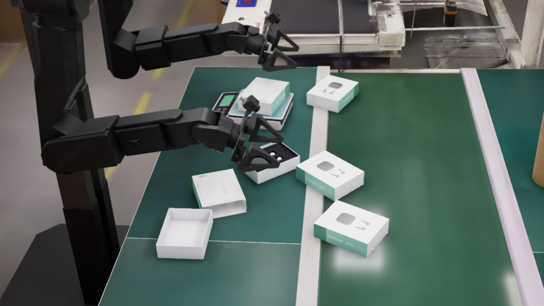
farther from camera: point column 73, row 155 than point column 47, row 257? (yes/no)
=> No
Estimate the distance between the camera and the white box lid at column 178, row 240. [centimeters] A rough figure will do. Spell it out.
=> One hundred fifty-eight centimetres
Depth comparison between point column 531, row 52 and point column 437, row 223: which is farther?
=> Point column 531, row 52
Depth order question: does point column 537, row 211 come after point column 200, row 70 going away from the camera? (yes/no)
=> No
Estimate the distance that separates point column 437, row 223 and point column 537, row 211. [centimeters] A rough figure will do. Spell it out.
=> Twenty-three centimetres
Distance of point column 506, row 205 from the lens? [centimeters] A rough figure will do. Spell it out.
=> One hundred sixty-five centimetres
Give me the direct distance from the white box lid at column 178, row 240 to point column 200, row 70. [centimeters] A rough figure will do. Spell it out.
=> Eighty-two centimetres
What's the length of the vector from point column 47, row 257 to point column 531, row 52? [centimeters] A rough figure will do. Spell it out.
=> One hundred sixty-two centimetres
